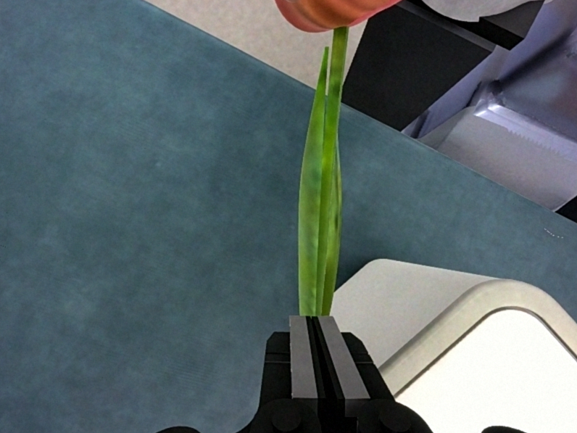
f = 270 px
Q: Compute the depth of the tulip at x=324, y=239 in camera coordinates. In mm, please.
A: Somewhere near 83 mm.
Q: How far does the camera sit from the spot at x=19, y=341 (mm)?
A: Depth: 277 mm.
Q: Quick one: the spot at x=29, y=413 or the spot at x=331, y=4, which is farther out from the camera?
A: The spot at x=29, y=413 is farther.
